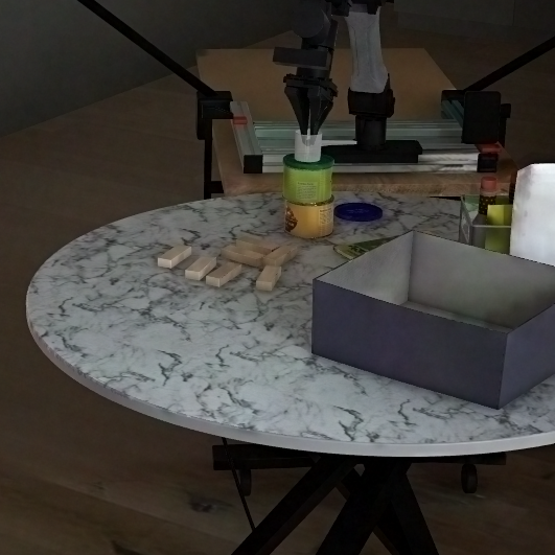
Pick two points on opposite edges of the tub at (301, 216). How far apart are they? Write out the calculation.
Physical size ≈ 8.3 cm
Edge pixels: (284, 216), (333, 216)
Size in pixels = 333 - 284 = 49 px
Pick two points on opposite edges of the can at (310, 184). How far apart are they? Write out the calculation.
Physical size ≈ 8.1 cm
Edge pixels: (283, 183), (331, 186)
Size in pixels = √((331 - 283)² + (186 - 183)²) = 48 px
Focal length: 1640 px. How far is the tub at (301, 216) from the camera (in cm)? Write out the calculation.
Distance from the camera = focal length × physical size / size in pixels = 1640 × 8.3 / 49 = 277.8 cm
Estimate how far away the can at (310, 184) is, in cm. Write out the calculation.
Distance from the camera = focal length × physical size / size in pixels = 1640 × 8.1 / 48 = 276.8 cm
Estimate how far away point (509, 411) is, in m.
2.170
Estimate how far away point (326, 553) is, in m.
2.613
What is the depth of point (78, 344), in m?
2.376
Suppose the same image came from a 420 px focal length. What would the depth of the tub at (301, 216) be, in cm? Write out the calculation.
Distance from the camera = focal length × physical size / size in pixels = 420 × 8.3 / 49 = 71.1 cm
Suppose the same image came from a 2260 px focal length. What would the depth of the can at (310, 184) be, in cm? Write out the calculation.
Distance from the camera = focal length × physical size / size in pixels = 2260 × 8.1 / 48 = 381.4 cm
